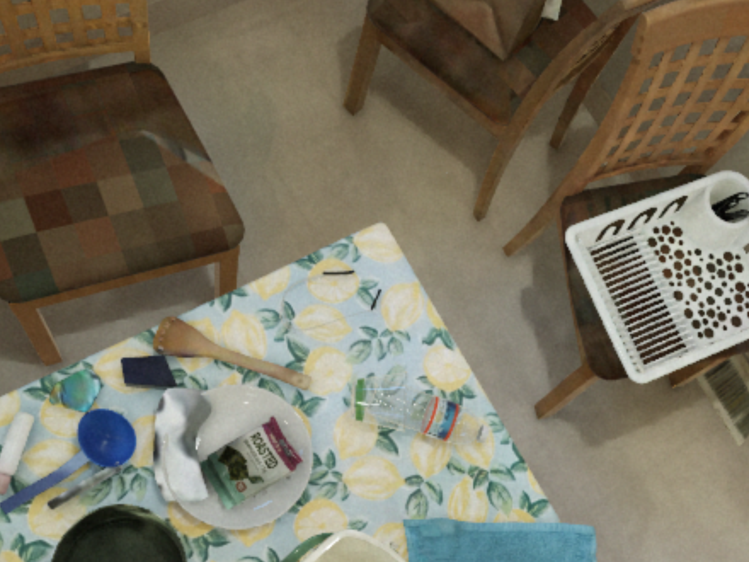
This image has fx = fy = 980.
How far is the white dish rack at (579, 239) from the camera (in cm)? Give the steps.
Physical size ≈ 34.8 cm
Opposite edges: (655, 195), (722, 350)
Apparent size = √((722 - 655)² + (350 - 195)²) = 169 px
Distance from the camera = focal length × physical size / apparent size = 980 × 34.8 / 169 = 201.8 cm
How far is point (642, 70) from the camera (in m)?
1.748
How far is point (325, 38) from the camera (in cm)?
252.8
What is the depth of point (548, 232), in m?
2.571
